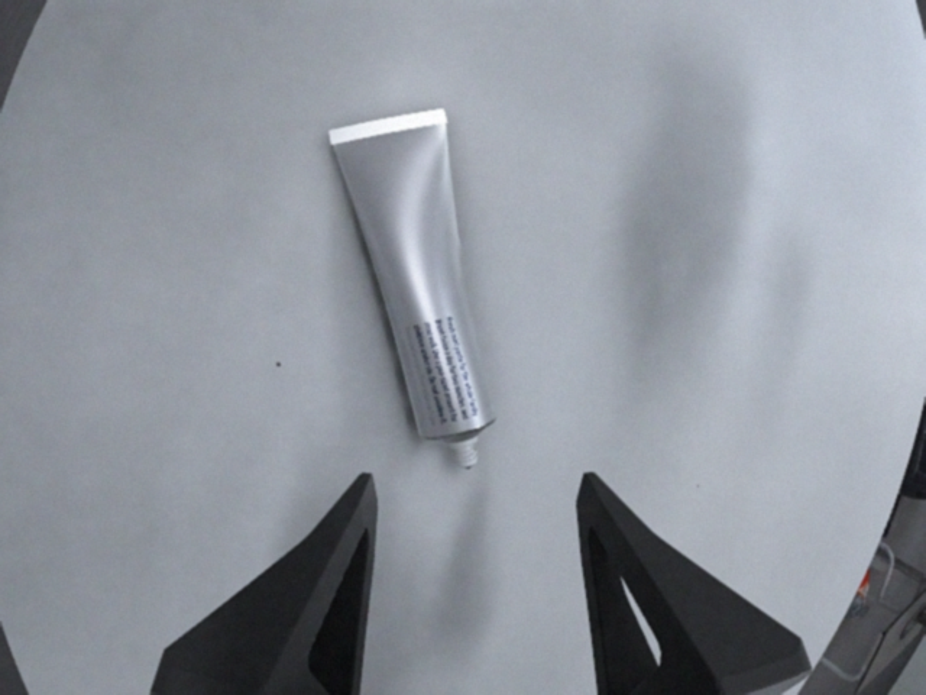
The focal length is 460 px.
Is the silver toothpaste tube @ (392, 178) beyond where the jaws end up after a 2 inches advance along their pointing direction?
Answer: Yes.
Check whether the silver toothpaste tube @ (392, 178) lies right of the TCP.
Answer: No.
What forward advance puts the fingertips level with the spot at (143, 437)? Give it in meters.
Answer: Roughly 0.05 meters.
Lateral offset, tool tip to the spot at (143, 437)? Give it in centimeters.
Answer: Around 16 centimeters to the left.
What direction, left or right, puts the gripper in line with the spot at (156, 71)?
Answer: Looks like left.
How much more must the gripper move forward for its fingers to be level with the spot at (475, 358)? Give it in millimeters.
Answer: Estimated 70 millimeters.
